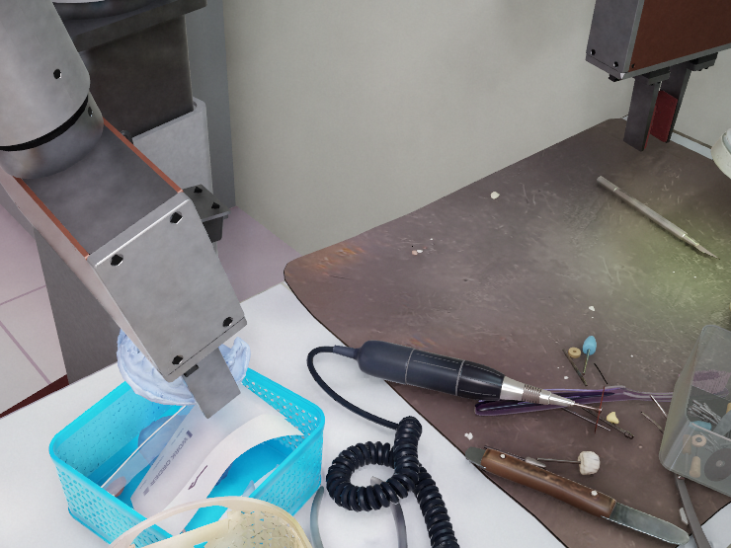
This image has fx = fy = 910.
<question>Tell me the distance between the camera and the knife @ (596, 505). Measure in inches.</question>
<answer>~23.4 inches</answer>
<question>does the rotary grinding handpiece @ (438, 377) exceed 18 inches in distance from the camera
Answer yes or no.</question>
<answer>yes</answer>
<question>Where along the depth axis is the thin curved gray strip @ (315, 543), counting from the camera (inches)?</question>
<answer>~22.4 inches</answer>
